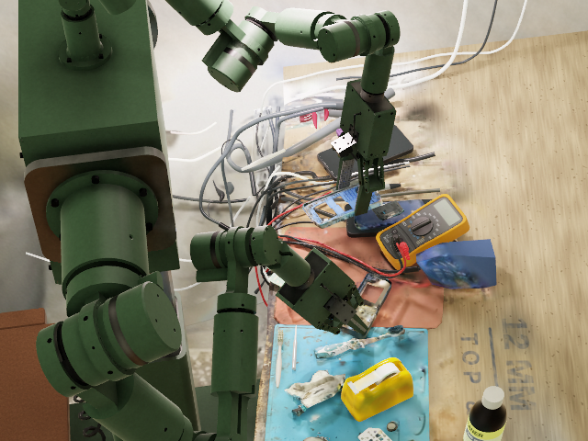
### What's the physical length of the yellow tape dispenser at (366, 388), in m?
0.11

### How long is the blue angular block at (476, 272), measured along its longest visible side, in m?
0.12

### need width of the yellow tape dispenser at (366, 388)
(Unit: m)
0.07

### What's the 3D distance the blue angular block at (476, 272) to the white teal toothbrush at (393, 331), in m?
0.18

### How wide is the blue angular block at (476, 272) where the fingers would close on it, in m?
0.08

### Determine the distance from the yellow tape dispenser at (366, 388) to the dark bottle at (482, 412). (Unit: m)
0.21

